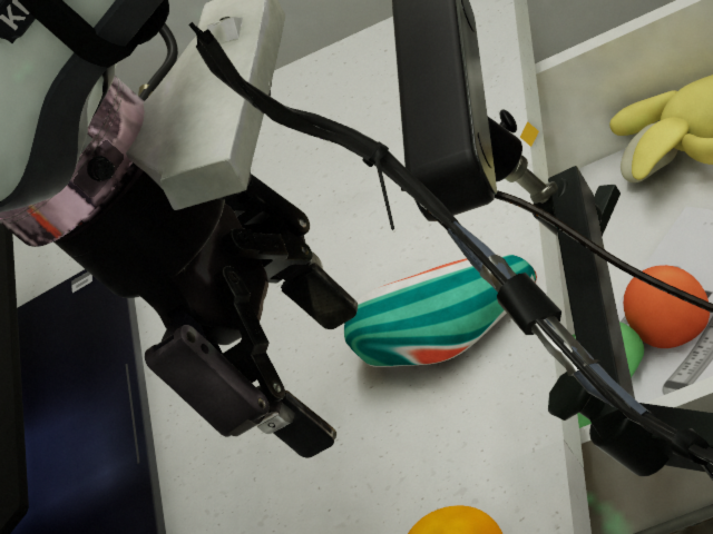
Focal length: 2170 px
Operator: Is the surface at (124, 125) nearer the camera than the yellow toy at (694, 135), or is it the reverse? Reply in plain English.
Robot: The closer one is the surface at (124, 125).
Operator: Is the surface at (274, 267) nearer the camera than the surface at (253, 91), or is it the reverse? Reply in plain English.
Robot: The closer one is the surface at (253, 91).
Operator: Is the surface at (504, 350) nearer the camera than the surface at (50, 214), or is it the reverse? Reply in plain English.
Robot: The closer one is the surface at (50, 214).
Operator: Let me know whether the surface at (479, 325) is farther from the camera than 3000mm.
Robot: No
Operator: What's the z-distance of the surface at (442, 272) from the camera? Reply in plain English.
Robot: Approximately 1283mm.
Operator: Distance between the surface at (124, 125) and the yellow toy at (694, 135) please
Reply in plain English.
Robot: 650mm
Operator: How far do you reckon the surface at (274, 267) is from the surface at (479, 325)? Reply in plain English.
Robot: Approximately 207mm.
